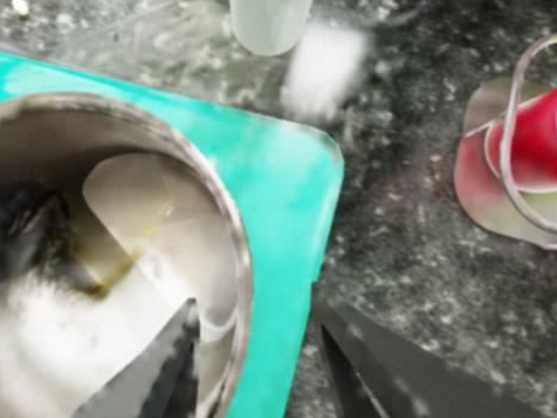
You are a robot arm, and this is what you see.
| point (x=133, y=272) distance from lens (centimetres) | 19.8 |
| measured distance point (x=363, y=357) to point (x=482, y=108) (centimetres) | 27.1 |
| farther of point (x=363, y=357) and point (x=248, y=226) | point (x=248, y=226) |
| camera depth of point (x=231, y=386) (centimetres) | 11.8 |
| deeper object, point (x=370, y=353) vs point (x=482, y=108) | point (x=482, y=108) |
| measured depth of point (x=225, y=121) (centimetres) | 23.6 |
